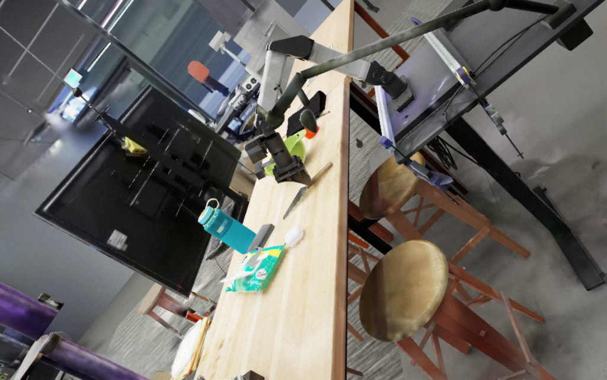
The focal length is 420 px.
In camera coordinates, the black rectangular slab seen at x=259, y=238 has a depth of 4.8 feet.
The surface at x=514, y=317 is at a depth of 4.5 feet.
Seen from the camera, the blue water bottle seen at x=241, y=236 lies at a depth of 4.9 feet.
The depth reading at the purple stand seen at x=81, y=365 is 2.6 feet.
